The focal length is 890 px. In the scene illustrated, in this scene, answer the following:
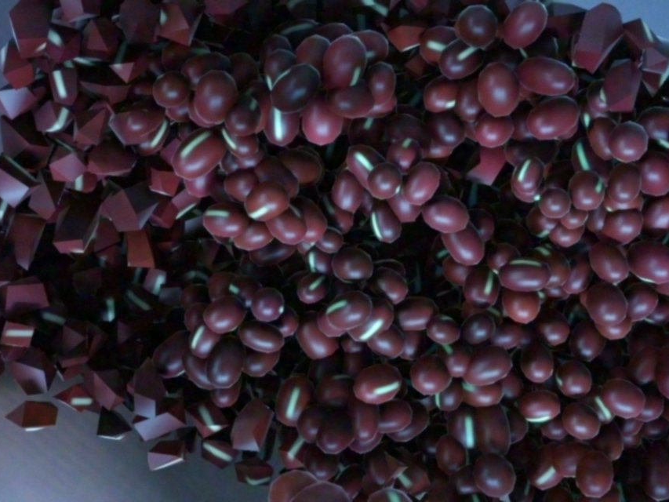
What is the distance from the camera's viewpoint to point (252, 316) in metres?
0.151

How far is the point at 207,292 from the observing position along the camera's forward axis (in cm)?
15.2

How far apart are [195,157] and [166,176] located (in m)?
0.016

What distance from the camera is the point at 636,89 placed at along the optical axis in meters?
0.137

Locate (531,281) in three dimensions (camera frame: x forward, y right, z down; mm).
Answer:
(144, 32, 5)

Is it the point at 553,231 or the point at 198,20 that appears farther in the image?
the point at 553,231

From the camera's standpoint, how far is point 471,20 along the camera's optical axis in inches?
5.16

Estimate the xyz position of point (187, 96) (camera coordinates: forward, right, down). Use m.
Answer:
(0.141, -0.023, -0.025)

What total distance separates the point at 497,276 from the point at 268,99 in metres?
0.049

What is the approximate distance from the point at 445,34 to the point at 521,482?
78 millimetres

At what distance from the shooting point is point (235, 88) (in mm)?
131

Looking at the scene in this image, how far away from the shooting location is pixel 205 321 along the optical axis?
0.460 ft

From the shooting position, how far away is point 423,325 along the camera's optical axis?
5.78 inches

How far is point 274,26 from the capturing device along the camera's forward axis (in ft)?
0.484

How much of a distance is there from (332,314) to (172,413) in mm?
30

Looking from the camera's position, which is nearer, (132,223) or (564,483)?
(132,223)

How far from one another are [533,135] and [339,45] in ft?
0.114

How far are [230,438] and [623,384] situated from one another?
6.6cm

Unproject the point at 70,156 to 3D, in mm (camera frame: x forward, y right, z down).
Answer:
(132, -39, -14)

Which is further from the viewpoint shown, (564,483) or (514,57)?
(564,483)

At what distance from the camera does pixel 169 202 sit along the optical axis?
152mm
